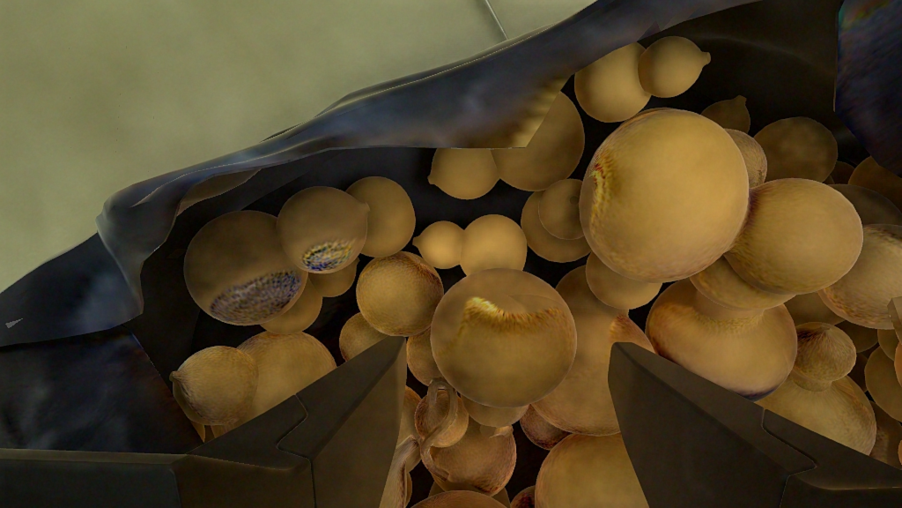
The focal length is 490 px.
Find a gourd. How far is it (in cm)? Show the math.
Position in the image: (476, 347)
Opposite edges: (464, 277), (543, 398)
Size in pixels = sqrt((543 - 464)^2 + (398 - 277)^2) = 145 px
Physical size: about 3.4 cm
Distance from the camera = focal length * physical size / size in pixels = 490 * 3.4 / 145 = 11.5 cm
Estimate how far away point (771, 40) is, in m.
0.12
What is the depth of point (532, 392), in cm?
11.0
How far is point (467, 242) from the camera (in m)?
0.14
